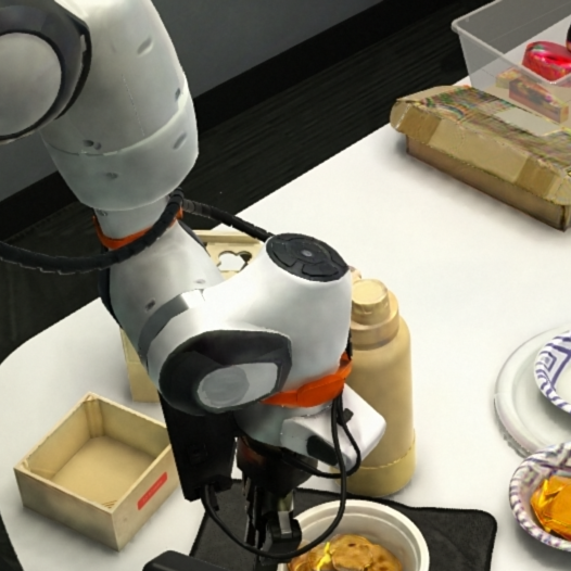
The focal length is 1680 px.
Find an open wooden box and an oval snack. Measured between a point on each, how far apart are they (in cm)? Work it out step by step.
Open wooden box: pixel (121, 479), depth ≈ 182.1 cm
Oval snack: pixel (343, 563), depth ≈ 165.6 cm
Offset across the image ≈ 24.4 cm
Depth offset = 182.1 − 165.6 = 16.5 cm
Distance = √(offset across the image² + depth offset²) = √(24.4² + 16.5²) = 29.5 cm
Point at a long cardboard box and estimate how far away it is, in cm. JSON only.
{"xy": [482, 124], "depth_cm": 212.6}
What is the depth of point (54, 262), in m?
1.149
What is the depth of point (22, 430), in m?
1.895
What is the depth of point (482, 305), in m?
1.989
